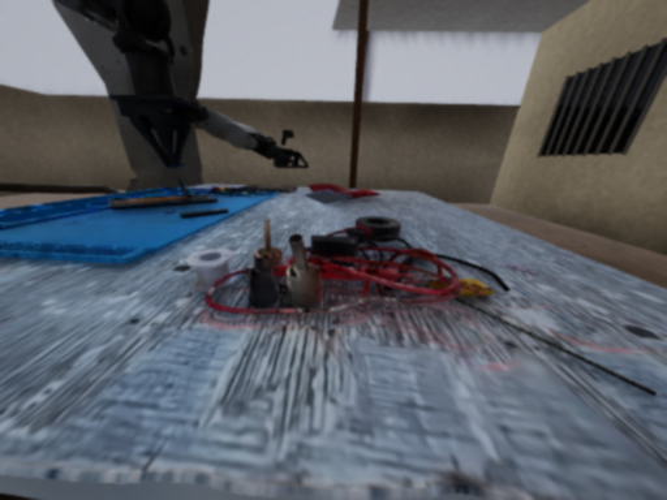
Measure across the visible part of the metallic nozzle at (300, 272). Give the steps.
Real size ≈ 4.9 cm
Endpoints: (300, 234), (300, 306)
Apparent size = 306 - 234 = 72 px
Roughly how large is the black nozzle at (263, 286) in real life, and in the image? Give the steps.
Real size ≈ 3.3 cm
Endpoints: (263, 257), (263, 306)
Apparent size = 306 - 257 = 49 px
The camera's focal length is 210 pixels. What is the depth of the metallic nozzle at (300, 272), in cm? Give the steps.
Depth = focal length × real size / apparent size = 210 × 4.9 / 72 = 14.3 cm
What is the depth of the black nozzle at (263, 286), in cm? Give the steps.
Depth = focal length × real size / apparent size = 210 × 3.3 / 49 = 14.1 cm
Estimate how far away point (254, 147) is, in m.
0.884
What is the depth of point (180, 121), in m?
0.372
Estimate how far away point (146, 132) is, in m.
0.350
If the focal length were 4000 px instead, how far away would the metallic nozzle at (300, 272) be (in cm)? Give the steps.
Depth = focal length × real size / apparent size = 4000 × 4.9 / 72 = 272.2 cm
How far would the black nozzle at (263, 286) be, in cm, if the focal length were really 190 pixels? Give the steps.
Depth = focal length × real size / apparent size = 190 × 3.3 / 49 = 12.8 cm
